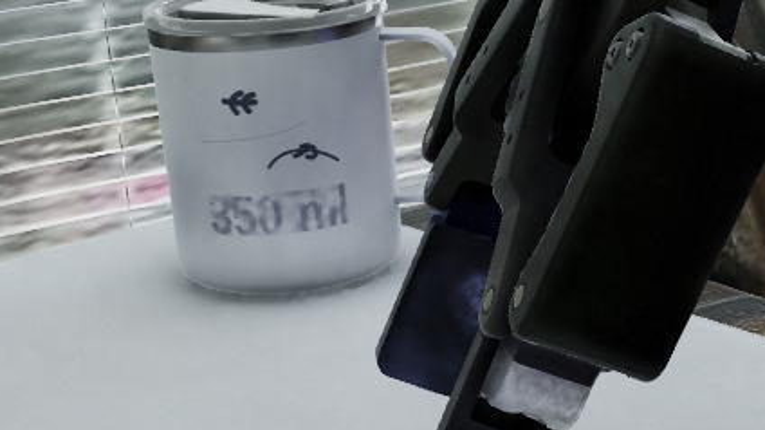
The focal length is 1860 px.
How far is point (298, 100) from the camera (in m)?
0.679
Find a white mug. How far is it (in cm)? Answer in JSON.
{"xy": [320, 143], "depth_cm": 68.7}
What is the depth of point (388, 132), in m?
0.717
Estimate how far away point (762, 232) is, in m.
0.888
